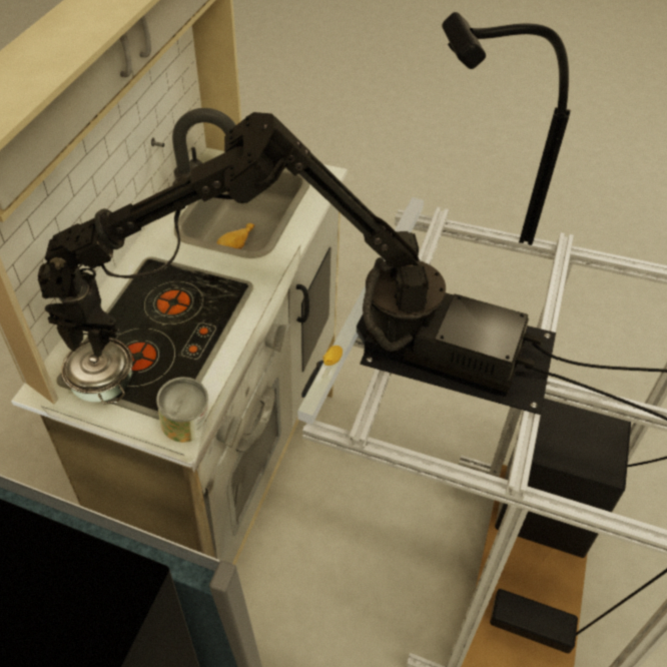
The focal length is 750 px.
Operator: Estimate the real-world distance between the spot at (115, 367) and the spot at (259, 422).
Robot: about 0.27 meters
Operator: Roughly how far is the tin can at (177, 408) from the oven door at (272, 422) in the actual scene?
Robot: about 0.41 meters
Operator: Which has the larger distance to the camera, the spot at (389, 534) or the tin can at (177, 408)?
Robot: the spot at (389, 534)
